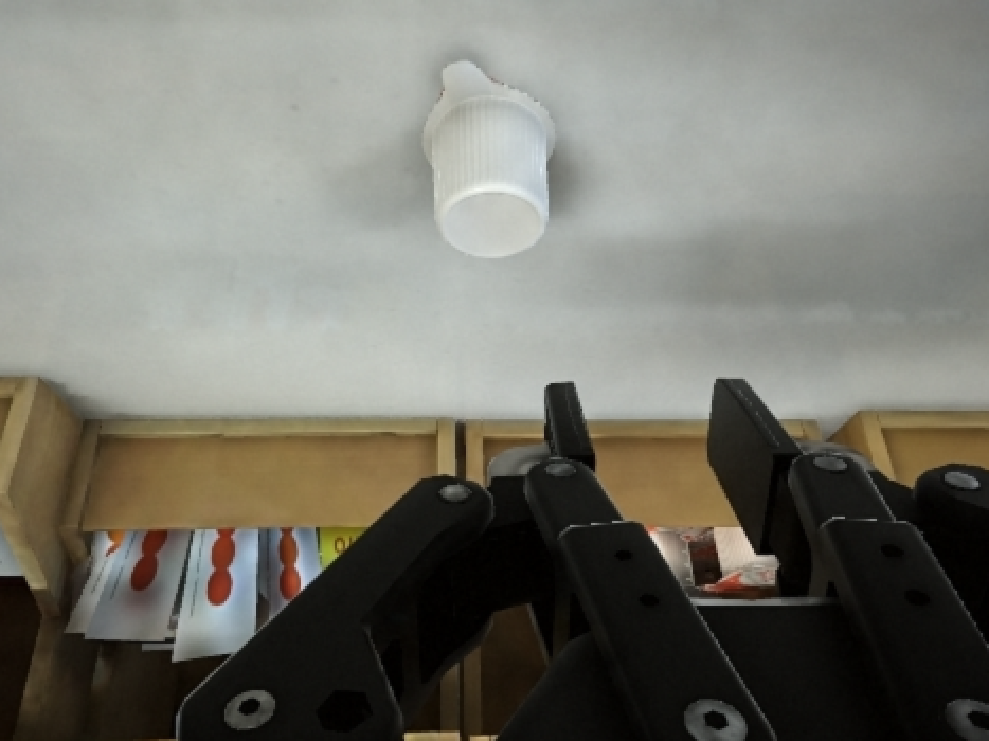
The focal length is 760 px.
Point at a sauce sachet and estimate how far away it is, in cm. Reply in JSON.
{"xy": [223, 591], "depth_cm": 31.3}
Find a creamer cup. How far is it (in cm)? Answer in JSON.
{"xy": [486, 219], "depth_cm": 18.3}
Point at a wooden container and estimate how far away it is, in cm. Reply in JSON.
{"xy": [301, 481], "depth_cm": 32.9}
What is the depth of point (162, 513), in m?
0.320
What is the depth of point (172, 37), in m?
0.170
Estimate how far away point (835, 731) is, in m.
0.079
